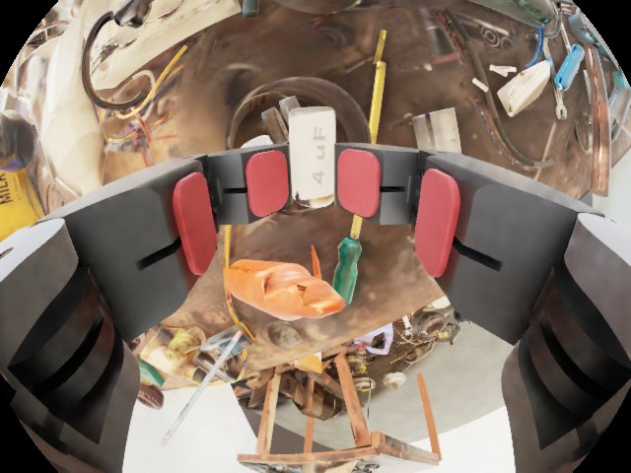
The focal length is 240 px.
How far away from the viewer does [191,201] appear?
7.1cm

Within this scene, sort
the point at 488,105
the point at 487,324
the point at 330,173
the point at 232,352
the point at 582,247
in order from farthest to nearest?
the point at 232,352 > the point at 488,105 > the point at 330,173 > the point at 487,324 > the point at 582,247

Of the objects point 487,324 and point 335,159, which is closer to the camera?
point 487,324

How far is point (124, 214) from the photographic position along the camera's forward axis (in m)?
0.047

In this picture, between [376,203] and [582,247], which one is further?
[376,203]

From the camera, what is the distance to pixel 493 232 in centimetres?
4.9

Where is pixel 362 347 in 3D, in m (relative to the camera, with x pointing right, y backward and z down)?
(0.197, -0.926, 0.467)

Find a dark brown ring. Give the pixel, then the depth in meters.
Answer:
[348,106], 0.167 meters

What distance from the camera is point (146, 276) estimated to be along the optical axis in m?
0.056

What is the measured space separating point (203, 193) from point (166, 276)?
35mm

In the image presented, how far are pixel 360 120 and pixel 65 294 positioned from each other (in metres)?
0.192

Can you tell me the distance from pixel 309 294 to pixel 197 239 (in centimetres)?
9.5

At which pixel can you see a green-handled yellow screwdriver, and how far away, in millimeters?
[346,265], 235 millimeters

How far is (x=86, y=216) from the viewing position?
0.126 feet

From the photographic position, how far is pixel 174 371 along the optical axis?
33.1 centimetres

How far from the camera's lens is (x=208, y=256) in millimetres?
85

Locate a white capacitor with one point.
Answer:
(310, 165)

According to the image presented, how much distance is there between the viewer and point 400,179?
0.110 meters

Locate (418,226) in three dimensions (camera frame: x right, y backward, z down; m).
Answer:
(0.039, -0.086, -0.004)

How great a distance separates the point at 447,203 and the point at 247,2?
0.766 ft
